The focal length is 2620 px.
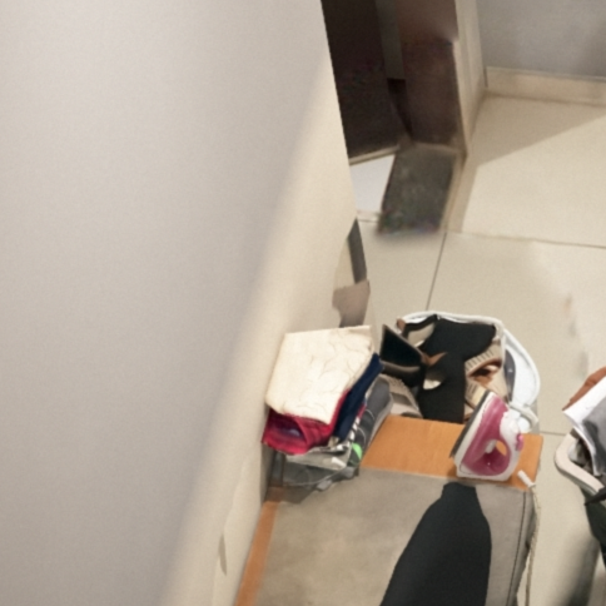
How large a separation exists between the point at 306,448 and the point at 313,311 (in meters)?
0.392

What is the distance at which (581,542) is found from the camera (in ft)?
18.176

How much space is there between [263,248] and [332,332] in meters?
0.260

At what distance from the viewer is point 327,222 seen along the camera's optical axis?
190.21 inches

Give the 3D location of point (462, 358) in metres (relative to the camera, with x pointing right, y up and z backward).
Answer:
(0.300, -0.105, -4.908)

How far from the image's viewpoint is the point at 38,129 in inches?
127.97

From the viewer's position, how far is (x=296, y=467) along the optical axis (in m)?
4.559

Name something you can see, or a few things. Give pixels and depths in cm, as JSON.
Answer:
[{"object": "black trousers", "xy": [455, 557], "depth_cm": 447.9}, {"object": "black cloth", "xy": [446, 402], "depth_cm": 484.6}, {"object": "folded cream garment", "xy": [322, 363], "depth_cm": 453.5}]

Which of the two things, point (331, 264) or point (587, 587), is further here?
point (587, 587)

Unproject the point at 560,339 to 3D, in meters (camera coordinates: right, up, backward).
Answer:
(0.577, -0.083, -5.863)

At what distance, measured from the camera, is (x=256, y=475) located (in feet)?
14.818

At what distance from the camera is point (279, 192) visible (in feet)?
14.638

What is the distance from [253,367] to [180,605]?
1.564 ft

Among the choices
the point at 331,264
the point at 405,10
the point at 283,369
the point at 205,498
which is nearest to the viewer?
the point at 205,498

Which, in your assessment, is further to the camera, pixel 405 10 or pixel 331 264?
pixel 405 10

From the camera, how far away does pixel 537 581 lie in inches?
216.40

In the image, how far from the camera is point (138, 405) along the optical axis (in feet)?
12.445

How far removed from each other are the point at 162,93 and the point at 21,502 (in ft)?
2.292
